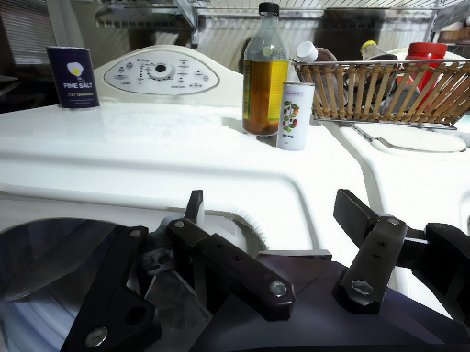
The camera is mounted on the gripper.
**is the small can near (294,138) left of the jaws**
No

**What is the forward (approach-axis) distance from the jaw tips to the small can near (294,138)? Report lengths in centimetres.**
About 15.7 centimetres

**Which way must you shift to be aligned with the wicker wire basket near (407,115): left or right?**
Right

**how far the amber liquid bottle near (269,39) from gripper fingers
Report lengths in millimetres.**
About 272 millimetres

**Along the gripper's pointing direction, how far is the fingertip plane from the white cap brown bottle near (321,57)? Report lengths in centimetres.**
About 29.6 centimetres

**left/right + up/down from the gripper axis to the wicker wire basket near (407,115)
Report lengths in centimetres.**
Right: 28.0 centimetres and up: 2.0 centimetres

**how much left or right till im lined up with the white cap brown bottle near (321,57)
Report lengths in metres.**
Right: 0.133 metres

